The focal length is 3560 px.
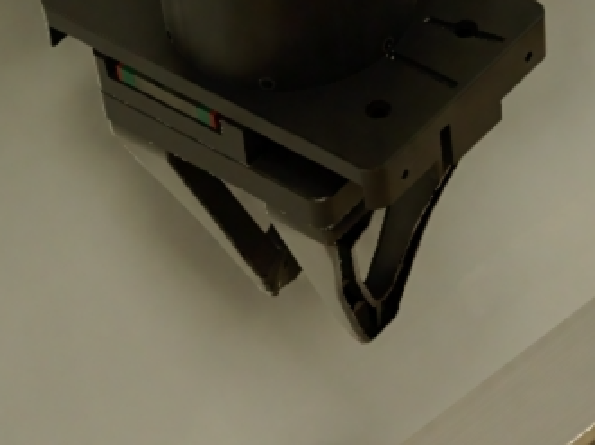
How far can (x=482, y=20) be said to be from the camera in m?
0.794

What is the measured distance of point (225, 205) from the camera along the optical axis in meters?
0.843

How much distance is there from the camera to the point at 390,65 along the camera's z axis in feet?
2.581

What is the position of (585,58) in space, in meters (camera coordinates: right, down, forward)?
(0.077, -0.044, 0.959)

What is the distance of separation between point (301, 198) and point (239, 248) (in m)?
0.071

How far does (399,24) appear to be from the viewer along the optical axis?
789 millimetres

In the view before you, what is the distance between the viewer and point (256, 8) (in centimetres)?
76.7

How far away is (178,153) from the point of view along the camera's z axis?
81.0 centimetres

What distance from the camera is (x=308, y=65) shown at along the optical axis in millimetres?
779

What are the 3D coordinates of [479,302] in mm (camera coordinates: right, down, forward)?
(48, 21, 950)

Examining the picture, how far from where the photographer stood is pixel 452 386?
94.8 centimetres

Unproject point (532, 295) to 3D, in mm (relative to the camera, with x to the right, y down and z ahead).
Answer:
(63, 20, 959)

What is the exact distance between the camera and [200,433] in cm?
90.9

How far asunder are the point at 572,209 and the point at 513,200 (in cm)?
2.0
